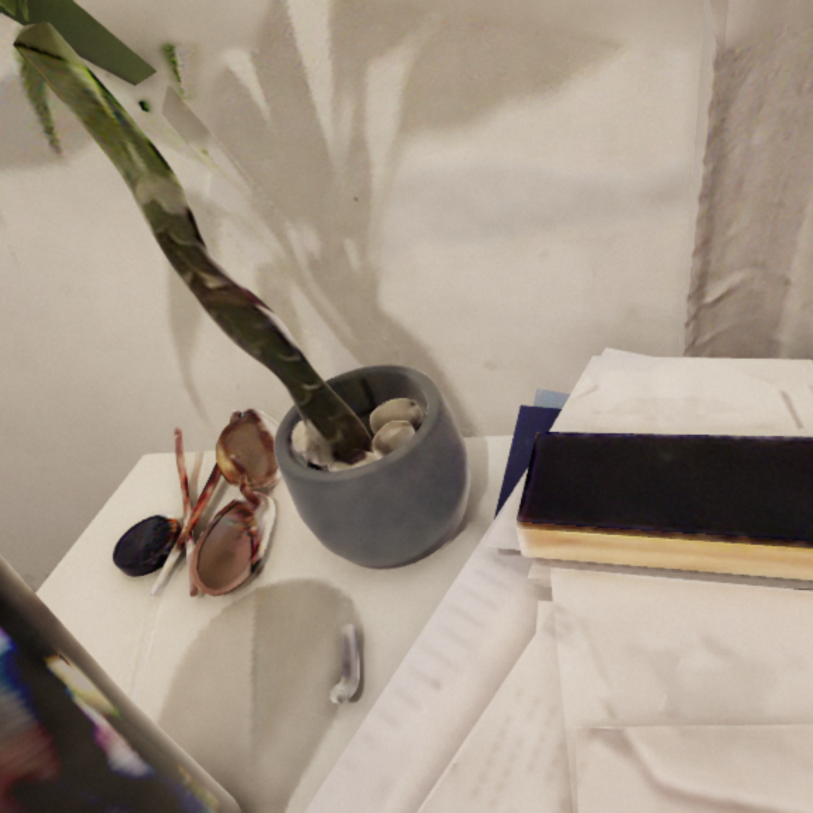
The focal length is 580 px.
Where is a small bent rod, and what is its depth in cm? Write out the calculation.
Pixel: (349, 647)
Endpoints: (341, 704), (355, 625)
Apparent size = √((355 − 341)² + (704 − 625)²) = 80 px
Real size ≈ 3.2 cm
Depth = focal length × real size / apparent size = 580 × 3.2 / 80 = 23.2 cm
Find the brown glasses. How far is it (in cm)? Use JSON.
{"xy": [213, 559], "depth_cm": 26.7}
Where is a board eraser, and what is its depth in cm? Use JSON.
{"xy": [785, 521], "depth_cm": 15.6}
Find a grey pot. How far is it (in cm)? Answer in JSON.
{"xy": [386, 491], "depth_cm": 22.5}
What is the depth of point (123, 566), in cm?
28.4
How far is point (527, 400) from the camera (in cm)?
34.7
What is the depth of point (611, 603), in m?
0.17
